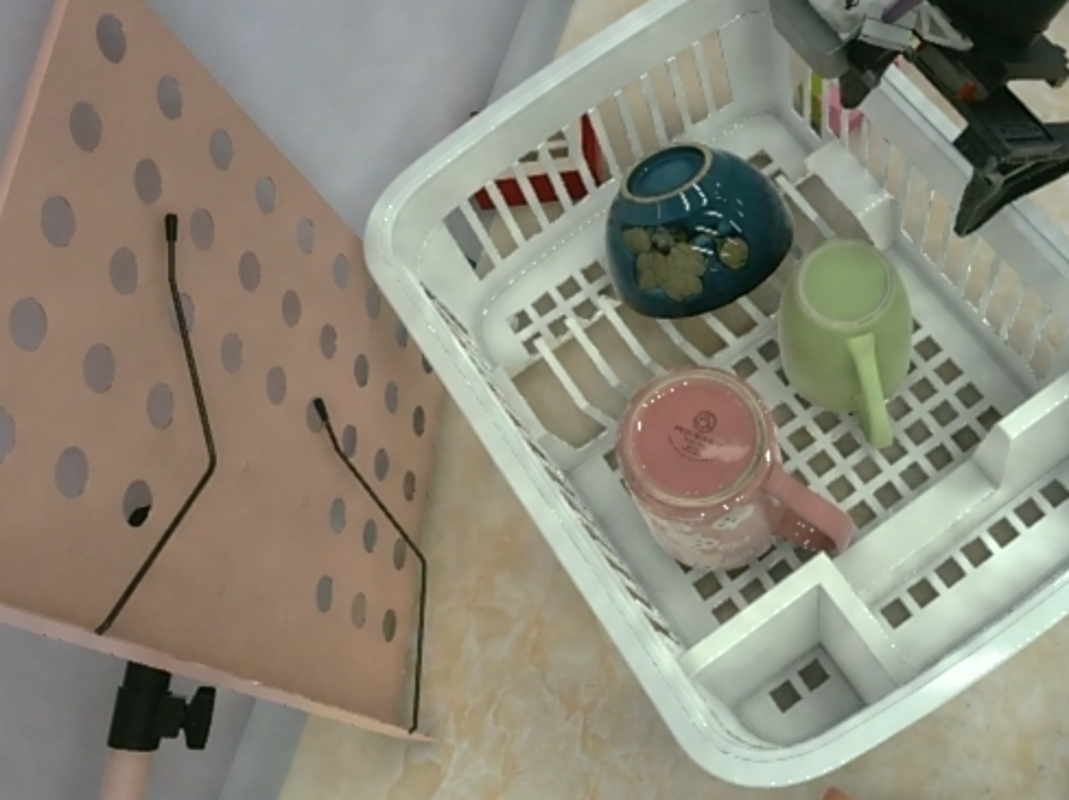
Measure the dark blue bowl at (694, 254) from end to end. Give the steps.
Physical size ≈ 11.7 cm
Opposite edges: (607, 269), (774, 186)
Size in the image = √((774 − 607)² + (269 − 186)²) = 186 px
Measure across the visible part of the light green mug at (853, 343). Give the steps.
Physical size ≈ 7.8 cm
Opposite edges: (778, 343), (911, 343)
Size in the image = 911 − 778 = 133 px
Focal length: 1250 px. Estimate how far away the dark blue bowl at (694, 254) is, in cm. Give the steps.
Distance from the camera = focal length × physical size ÷ size in the image = 1250 × 11.7 ÷ 186 = 78.6 cm
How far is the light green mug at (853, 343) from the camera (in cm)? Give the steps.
Distance from the camera = focal length × physical size ÷ size in the image = 1250 × 7.8 ÷ 133 = 73.3 cm
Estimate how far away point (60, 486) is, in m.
0.575
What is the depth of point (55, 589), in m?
0.472
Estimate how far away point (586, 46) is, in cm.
76.8
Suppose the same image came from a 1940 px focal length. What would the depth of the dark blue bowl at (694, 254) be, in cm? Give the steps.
Distance from the camera = focal length × physical size ÷ size in the image = 1940 × 11.7 ÷ 186 = 122.0 cm
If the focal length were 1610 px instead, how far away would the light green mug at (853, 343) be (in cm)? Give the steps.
Distance from the camera = focal length × physical size ÷ size in the image = 1610 × 7.8 ÷ 133 = 94.4 cm
